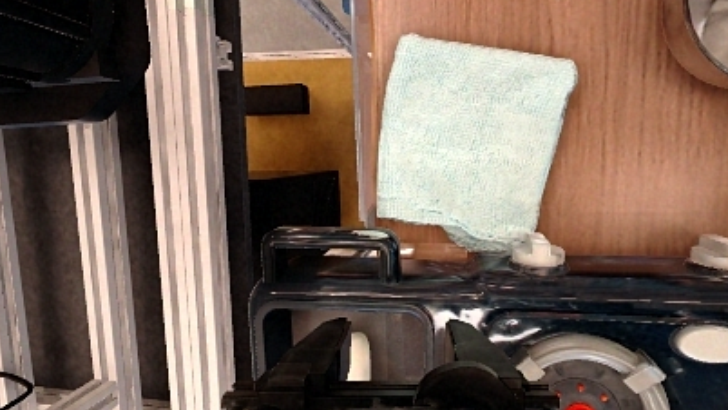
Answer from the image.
Query: Please estimate how far the light teal cloth seen at x=489, y=187 lies ahead of the gripper tips along its pointing axis. (in cm) Reply in plain English.
Result: For the fingertips to be even with the light teal cloth seen at x=489, y=187, the arm must advance 5.4 cm.
Query: Please estimate how far the point at x=145, y=144 lies ahead of the gripper tips along its pointing axis. (in cm) Reply in plain English.
Result: For the fingertips to be even with the point at x=145, y=144, the arm must advance 13.2 cm.
Query: Please estimate how far the point at x=477, y=9 lies ahead of the gripper tips along its pointing axis. (in cm) Reply in plain English.
Result: For the fingertips to be even with the point at x=477, y=9, the arm must advance 5.0 cm.
